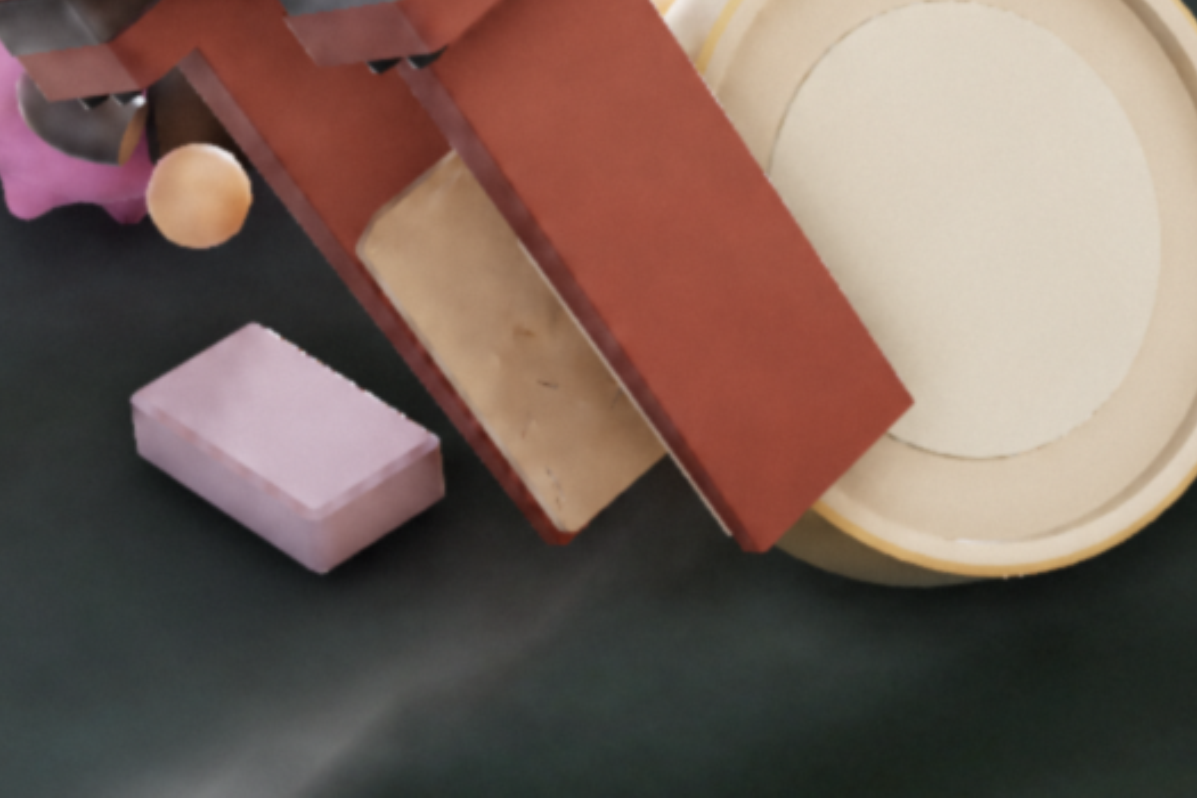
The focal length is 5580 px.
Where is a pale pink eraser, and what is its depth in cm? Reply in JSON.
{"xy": [217, 406], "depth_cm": 61.3}
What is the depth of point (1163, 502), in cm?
58.6
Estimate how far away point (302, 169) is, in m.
0.570
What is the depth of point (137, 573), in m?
0.607
